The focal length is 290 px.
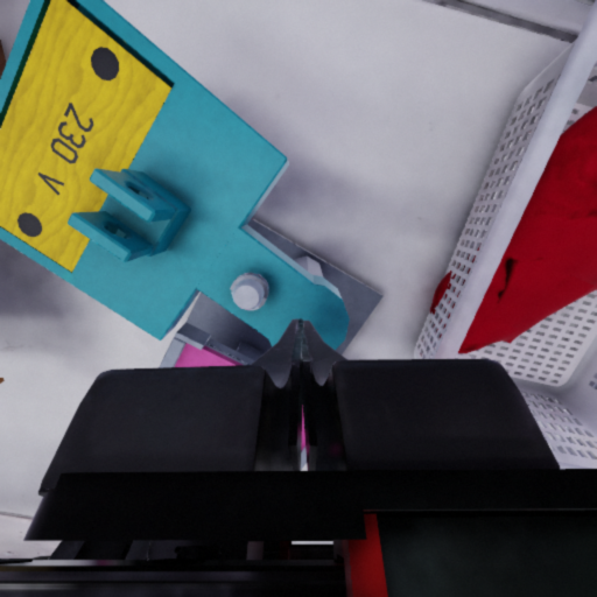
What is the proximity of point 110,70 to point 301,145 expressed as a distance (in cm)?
16.6

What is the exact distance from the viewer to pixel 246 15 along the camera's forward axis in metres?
0.240

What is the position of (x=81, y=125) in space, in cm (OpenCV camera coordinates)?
(-10.9, -8.7, 14.5)

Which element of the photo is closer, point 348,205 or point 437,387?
point 437,387

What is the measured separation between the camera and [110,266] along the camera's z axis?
0.550 feet

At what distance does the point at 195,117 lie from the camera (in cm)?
14.3

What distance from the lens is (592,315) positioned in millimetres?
318

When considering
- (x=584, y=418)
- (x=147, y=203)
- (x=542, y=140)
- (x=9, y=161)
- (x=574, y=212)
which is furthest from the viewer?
(x=584, y=418)

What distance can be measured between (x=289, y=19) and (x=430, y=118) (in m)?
0.147

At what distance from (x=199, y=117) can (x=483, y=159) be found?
26.2 centimetres

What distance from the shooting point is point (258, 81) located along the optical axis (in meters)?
0.255

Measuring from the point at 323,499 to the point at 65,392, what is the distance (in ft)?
1.498

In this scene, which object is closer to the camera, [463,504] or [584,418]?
[463,504]

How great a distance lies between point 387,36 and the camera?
24.4 cm

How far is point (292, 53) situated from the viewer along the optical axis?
0.248 m

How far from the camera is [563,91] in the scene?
167 mm

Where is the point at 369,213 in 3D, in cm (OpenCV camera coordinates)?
(7.1, -8.5, 29.0)
